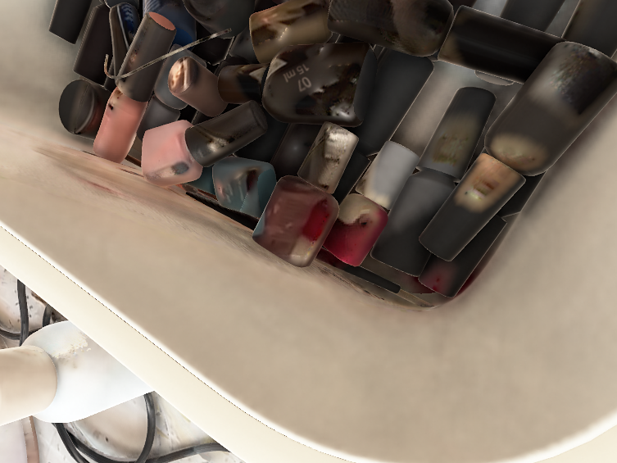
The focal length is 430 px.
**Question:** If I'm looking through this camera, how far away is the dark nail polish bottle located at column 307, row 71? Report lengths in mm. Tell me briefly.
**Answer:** I'd say 171mm.

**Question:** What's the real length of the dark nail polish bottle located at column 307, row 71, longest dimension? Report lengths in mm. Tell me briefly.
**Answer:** That's around 70mm.

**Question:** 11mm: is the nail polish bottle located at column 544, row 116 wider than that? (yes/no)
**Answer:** yes

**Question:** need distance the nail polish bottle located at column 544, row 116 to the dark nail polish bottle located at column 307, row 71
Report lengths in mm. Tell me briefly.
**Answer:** Estimated: 85mm.

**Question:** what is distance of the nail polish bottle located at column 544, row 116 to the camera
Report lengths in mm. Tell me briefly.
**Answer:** The nail polish bottle located at column 544, row 116 sits about 132mm away.

